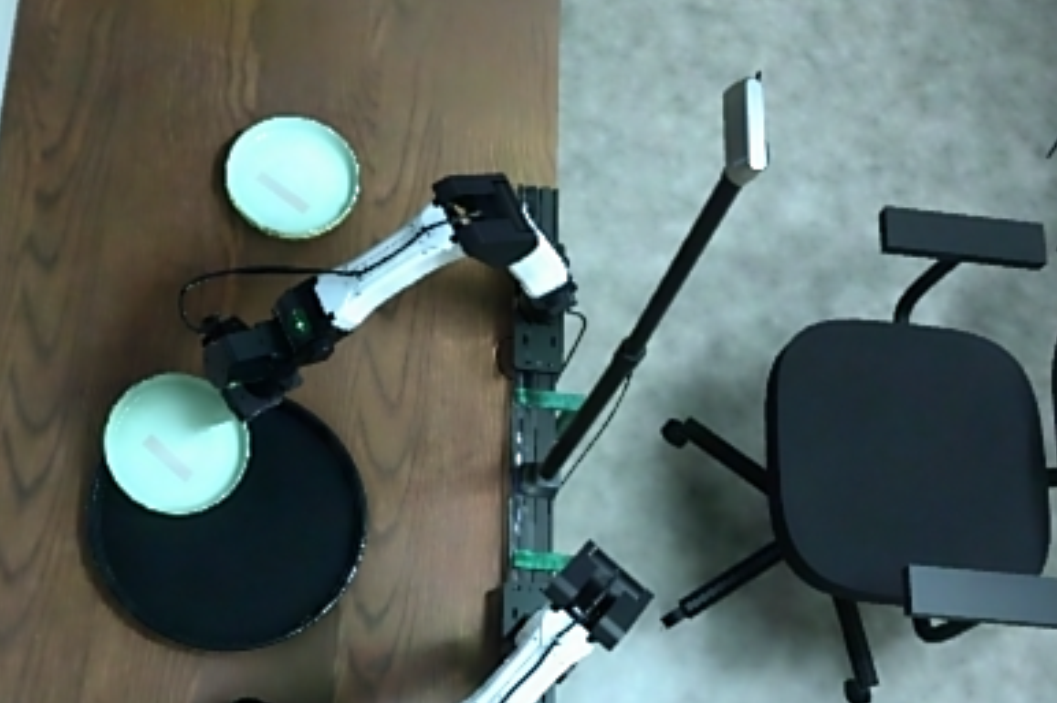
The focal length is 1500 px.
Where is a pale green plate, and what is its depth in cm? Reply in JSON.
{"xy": [184, 458], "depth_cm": 197.0}
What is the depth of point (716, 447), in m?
2.82
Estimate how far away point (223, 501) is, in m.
1.99
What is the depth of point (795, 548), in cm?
236.3
